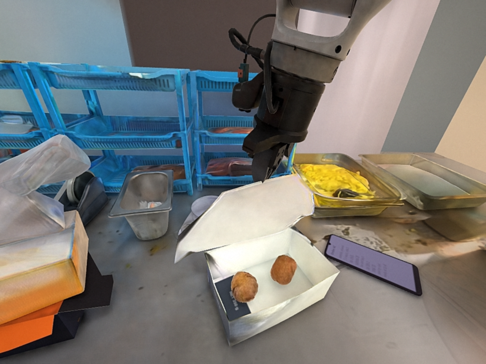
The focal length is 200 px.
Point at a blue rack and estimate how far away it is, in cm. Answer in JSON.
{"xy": [115, 171], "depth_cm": 70.1}
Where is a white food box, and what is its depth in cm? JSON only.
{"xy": [262, 215], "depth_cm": 33.6}
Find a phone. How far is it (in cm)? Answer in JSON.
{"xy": [364, 263], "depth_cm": 40.9}
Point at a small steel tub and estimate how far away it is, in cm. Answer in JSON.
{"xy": [141, 197], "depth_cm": 52.2}
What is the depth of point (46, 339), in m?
0.267
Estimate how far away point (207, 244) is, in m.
0.319
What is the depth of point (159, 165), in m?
0.710
